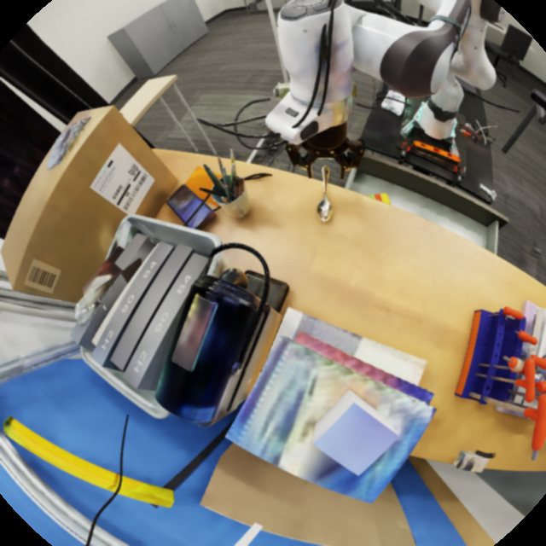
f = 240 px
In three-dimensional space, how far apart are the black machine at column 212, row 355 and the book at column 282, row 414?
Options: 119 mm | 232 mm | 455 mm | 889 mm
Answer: 119 mm
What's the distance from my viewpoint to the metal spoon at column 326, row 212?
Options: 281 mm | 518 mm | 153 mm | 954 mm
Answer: 518 mm
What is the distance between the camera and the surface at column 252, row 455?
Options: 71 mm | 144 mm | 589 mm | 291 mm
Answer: 589 mm
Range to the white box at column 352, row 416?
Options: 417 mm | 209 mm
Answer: 209 mm
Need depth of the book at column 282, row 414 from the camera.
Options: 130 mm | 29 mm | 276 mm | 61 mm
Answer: 276 mm
